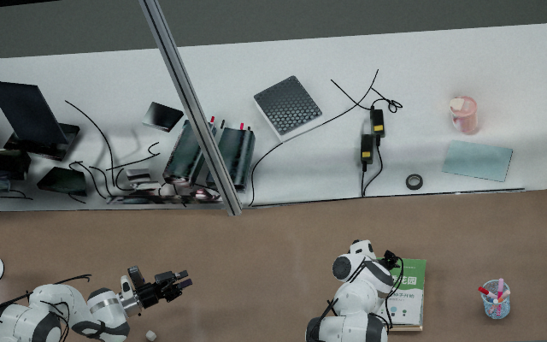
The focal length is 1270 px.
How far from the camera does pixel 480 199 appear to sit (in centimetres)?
435.3

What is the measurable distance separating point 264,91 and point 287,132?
228 millimetres

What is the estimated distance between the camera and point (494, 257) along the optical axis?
4.21 meters

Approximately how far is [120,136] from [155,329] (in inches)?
34.56

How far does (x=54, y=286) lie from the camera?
3793mm

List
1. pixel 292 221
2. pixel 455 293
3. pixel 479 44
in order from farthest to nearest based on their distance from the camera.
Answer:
1. pixel 479 44
2. pixel 292 221
3. pixel 455 293

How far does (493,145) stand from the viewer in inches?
176.15

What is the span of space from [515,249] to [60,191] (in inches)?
66.55

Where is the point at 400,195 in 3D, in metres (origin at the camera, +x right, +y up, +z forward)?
(0.441, -0.085, 4.431)

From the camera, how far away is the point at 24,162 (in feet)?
15.79

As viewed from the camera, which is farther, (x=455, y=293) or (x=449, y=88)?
(x=449, y=88)

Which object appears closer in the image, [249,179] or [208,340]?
[208,340]

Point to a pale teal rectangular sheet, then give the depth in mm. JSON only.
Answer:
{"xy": [483, 160], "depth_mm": 4442}

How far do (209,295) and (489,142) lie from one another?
1.12m

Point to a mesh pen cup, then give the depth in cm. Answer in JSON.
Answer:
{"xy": [503, 311], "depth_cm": 408.6}

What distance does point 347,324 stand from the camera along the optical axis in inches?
132.66

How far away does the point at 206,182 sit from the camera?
4588 millimetres

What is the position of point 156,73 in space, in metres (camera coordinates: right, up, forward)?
(-0.458, 0.381, 5.006)

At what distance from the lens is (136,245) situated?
4539mm
